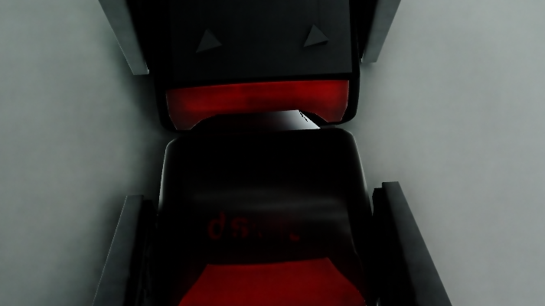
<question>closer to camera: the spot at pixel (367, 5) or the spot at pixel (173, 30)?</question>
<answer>the spot at pixel (173, 30)</answer>
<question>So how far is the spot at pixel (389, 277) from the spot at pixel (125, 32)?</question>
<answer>about 8.4 cm</answer>
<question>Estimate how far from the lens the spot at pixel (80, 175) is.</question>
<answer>about 25.8 cm</answer>
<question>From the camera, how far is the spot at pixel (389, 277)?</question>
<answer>about 21.4 cm</answer>
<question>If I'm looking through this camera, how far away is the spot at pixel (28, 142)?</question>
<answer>about 26.1 cm</answer>
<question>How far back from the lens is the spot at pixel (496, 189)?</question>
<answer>about 25.7 cm</answer>
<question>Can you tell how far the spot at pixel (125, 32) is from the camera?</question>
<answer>about 23.7 cm</answer>
